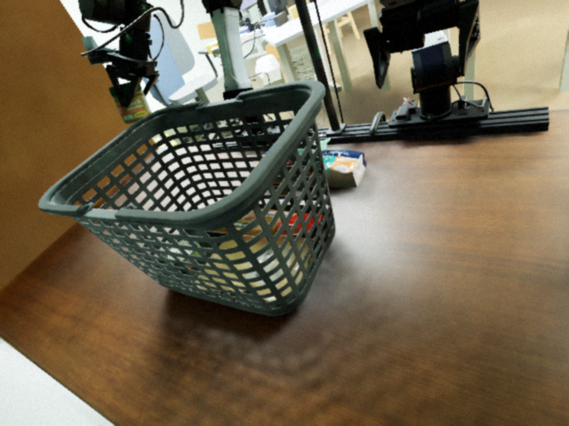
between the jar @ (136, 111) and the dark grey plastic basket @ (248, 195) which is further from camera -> the jar
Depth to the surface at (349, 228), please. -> 0.629 m
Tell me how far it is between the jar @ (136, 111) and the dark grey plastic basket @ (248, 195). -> 0.553 m
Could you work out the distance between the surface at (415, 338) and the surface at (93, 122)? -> 1.192 m
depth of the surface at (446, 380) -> 0.388 m
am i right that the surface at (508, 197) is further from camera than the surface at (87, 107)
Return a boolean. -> false
